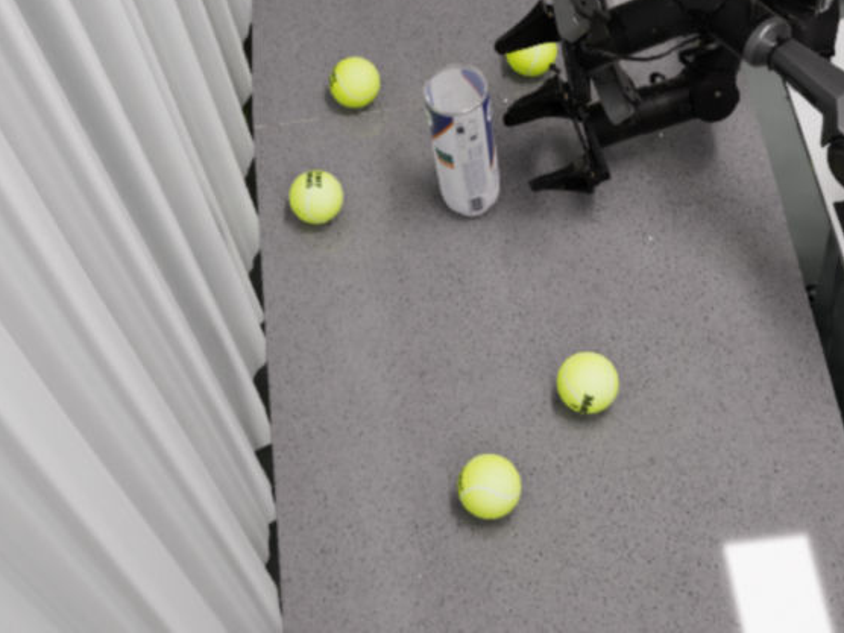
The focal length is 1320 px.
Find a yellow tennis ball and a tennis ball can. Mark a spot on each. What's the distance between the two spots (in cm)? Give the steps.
Yellow tennis ball: at (360, 78), depth: about 173.1 cm
Tennis ball can: at (457, 157), depth: about 154.0 cm
Offset in the image plane: about 16.1 cm
Depth offset = 173.1 - 154.0 = 19.1 cm
Distance = sqrt(offset in the image plane^2 + depth offset^2) = sqrt(16.1^2 + 19.1^2) = 25.0 cm
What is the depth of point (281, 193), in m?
1.711
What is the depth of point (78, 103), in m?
1.018
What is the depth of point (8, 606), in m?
0.693
